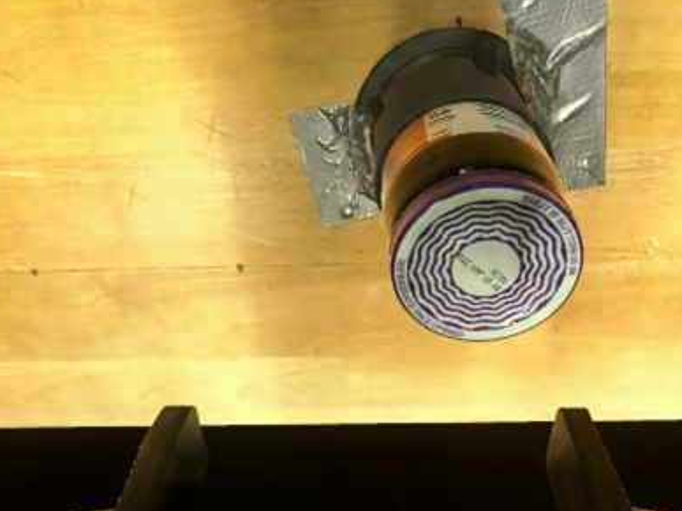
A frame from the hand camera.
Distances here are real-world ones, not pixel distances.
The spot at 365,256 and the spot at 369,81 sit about 10.9 centimeters from each other.
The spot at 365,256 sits 34.7 centimeters from the camera.
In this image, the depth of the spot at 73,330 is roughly 39.8 centimeters.
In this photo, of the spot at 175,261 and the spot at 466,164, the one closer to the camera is the spot at 466,164.
